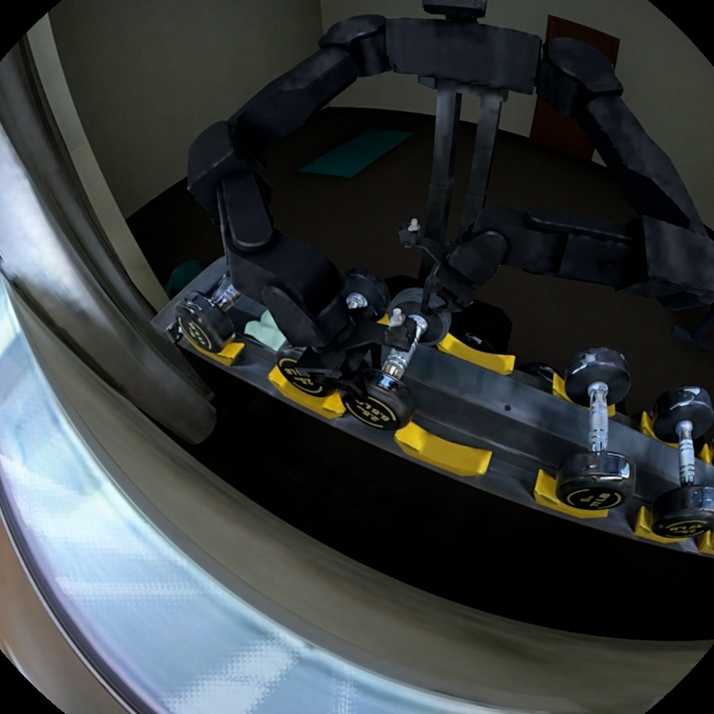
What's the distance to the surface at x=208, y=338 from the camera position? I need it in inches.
approx. 19.9 in
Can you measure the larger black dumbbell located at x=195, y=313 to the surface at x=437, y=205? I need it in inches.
approx. 24.4 in
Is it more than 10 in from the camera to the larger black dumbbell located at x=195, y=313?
yes
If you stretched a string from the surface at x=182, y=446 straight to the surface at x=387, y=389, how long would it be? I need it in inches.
approx. 46.6 in
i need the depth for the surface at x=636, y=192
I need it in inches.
approx. 11.6 in
